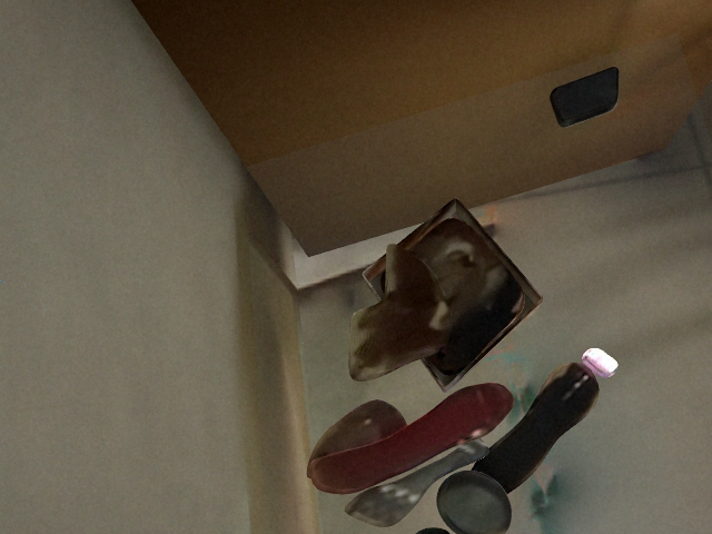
(1) From where this photo was taken, how far away is the grey metallic utensil @ (375, 500)? Answer in centimeters.
Solution: 36.6 centimeters
(2) camera to the point at (611, 374) distance pls
Answer in centimeters.
Solution: 37.1 centimeters
(3) How far does the camera sit from the point at (514, 399)? Answer in centimeters.
Solution: 37.3 centimeters
(4) Depth estimate for the point at (412, 464), please. Answer in centimeters.
Solution: 36.8 centimeters
(5) how about the point at (428, 257), is it farther than 80 centimeters from the camera
Solution: no
(6) The point at (445, 257): less than 92 centimeters from camera?
Solution: yes
